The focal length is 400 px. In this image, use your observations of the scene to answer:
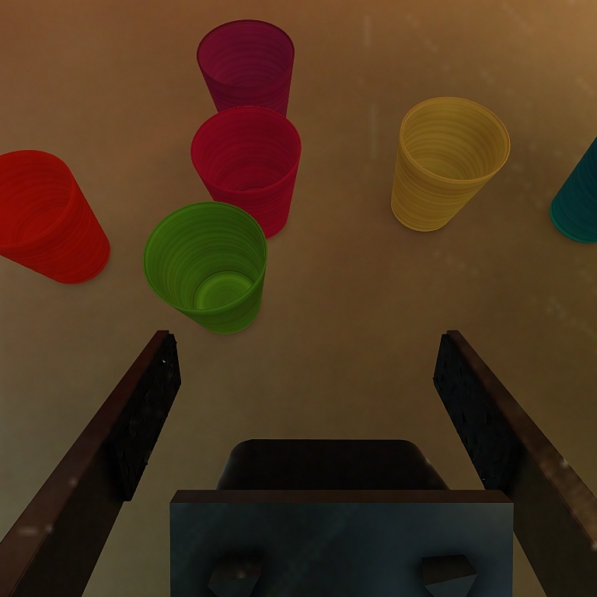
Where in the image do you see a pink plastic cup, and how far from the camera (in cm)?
(253, 173), 34.0 cm

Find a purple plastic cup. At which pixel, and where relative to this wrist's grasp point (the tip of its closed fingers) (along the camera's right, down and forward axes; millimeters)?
(235, 48), offset (-57, -234, 190)

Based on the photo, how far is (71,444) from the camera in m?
0.278

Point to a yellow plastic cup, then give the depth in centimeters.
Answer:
(451,132), 31.2 centimeters

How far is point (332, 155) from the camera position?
1.225ft

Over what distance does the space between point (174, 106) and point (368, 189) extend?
21.1 centimetres

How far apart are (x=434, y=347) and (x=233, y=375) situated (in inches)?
6.07

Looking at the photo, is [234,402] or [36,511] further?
[234,402]

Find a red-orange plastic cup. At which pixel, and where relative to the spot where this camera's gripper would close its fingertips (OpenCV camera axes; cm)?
(69, 239), offset (-15.8, -6.2, 12.2)

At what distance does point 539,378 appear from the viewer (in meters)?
0.296

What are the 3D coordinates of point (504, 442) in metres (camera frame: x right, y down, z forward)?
(0.051, 0.036, 0.098)

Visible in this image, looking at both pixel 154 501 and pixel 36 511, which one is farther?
pixel 154 501

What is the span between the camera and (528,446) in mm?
93

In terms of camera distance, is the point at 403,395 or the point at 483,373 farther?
the point at 403,395

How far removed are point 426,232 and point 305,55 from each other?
240 mm

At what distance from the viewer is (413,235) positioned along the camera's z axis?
0.341m

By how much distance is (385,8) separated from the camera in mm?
452

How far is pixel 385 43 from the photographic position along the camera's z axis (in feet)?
1.412

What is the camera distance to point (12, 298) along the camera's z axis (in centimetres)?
31.9

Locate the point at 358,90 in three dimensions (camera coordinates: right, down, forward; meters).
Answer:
(0.061, -0.211, 0.405)

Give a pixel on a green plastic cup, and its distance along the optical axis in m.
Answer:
[219, 284], 0.321 m

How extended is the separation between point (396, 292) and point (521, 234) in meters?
0.124
